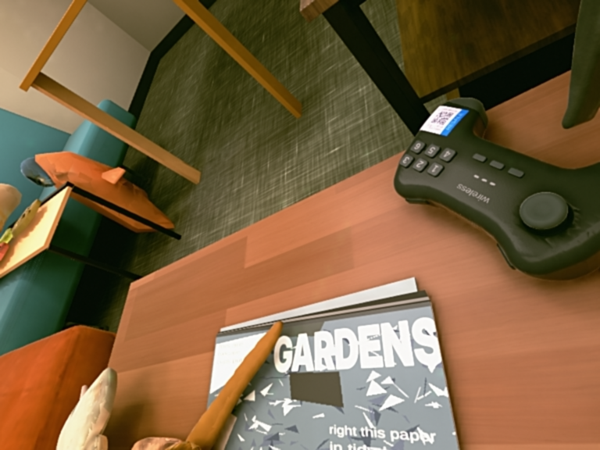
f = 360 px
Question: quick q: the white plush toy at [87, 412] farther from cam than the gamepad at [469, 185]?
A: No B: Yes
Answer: B

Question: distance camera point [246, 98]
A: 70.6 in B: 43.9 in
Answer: A

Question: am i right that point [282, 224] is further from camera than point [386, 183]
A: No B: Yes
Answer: B

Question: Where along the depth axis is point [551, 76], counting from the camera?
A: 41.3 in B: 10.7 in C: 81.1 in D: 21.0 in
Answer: D

